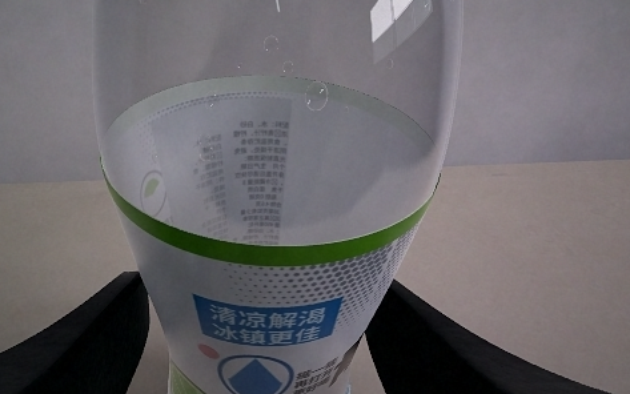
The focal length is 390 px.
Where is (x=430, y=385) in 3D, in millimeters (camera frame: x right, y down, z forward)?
(25, 42, 89)

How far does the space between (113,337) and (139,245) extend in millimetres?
40

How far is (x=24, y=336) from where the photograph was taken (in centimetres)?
17.7

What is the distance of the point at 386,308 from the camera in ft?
0.368

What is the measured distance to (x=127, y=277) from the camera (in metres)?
0.107

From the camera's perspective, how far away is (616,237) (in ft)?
0.976

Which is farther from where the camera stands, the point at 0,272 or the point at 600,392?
the point at 0,272

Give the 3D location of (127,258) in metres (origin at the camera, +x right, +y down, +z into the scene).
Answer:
(-0.114, 0.038, 0.224)

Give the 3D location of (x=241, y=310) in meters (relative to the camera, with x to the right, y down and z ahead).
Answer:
(-0.013, 0.019, 0.065)

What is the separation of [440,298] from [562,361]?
0.201 ft

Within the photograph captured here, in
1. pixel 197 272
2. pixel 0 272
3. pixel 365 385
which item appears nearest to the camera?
pixel 197 272

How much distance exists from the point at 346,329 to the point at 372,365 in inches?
5.00

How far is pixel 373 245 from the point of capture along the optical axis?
62 millimetres

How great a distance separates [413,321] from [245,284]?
54 mm

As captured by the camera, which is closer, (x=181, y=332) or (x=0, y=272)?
(x=181, y=332)

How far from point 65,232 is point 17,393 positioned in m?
0.212

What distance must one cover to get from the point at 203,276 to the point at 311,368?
0.038m

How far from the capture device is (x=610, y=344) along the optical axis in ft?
0.728

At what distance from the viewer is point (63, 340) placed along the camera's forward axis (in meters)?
0.075

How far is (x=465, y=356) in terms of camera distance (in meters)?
0.082

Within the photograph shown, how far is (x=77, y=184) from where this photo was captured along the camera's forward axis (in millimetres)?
274

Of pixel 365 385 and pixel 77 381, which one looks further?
pixel 365 385

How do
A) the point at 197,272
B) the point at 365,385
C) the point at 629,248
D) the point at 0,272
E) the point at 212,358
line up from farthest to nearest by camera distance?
the point at 629,248, the point at 0,272, the point at 365,385, the point at 212,358, the point at 197,272
